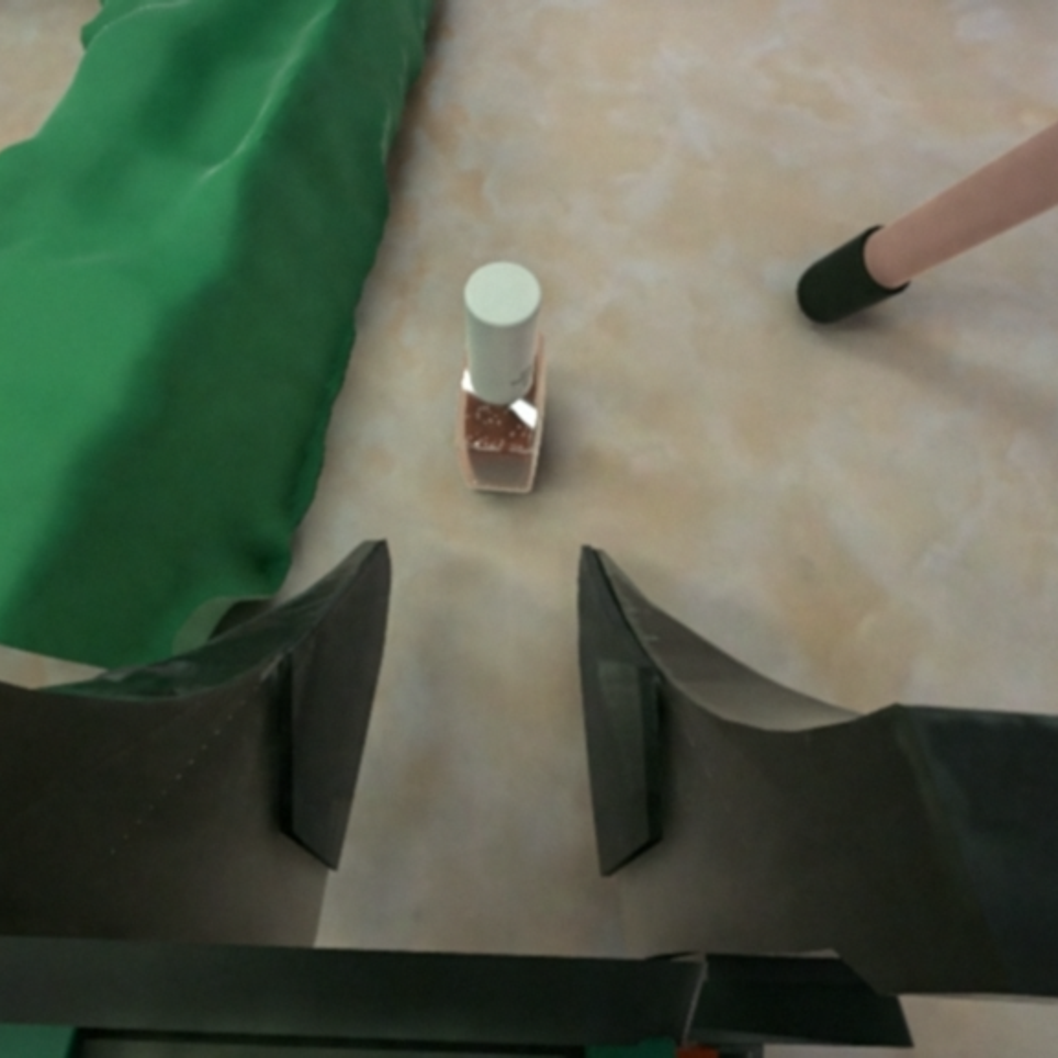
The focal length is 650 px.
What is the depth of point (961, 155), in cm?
21.9
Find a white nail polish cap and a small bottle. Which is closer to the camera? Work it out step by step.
White nail polish cap: at (493, 338), depth ≈ 13.2 cm
Small bottle: at (498, 447), depth ≈ 15.6 cm
Comparison: 13.2 < 15.6
Answer: white nail polish cap
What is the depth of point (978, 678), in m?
0.170
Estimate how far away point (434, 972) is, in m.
0.027
